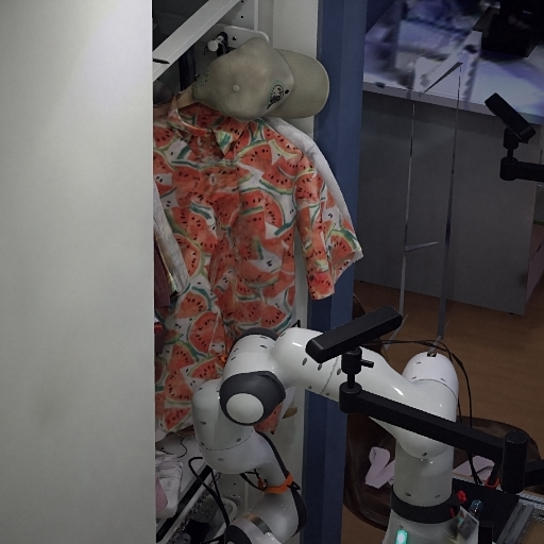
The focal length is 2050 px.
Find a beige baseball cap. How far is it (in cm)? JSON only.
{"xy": [233, 94], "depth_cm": 386.3}
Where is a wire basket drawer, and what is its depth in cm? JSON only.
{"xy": [170, 534], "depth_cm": 412.3}
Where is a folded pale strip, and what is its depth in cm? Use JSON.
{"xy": [378, 473], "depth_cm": 486.1}
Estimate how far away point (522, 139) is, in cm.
406.9
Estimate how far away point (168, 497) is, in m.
4.040
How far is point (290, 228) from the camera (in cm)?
403.3
